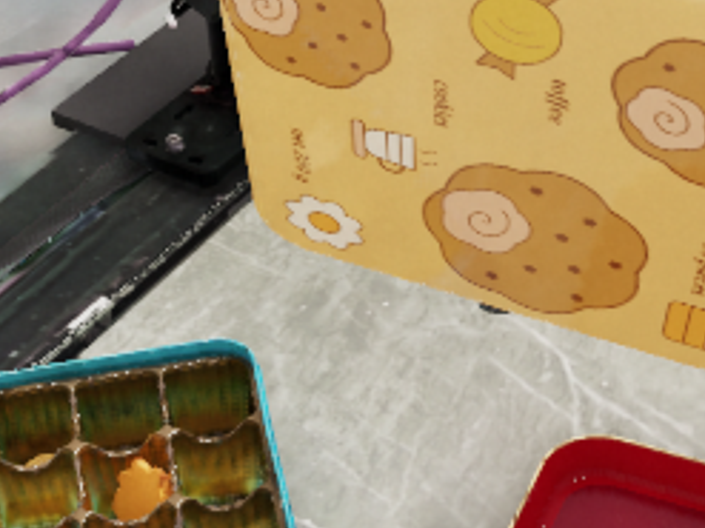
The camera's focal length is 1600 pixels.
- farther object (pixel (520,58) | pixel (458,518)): Pixel (458,518)
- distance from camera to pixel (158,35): 1.07 metres
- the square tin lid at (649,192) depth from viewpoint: 0.49 metres
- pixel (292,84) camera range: 0.52 metres
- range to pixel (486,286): 0.57 metres
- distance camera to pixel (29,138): 1.01 metres
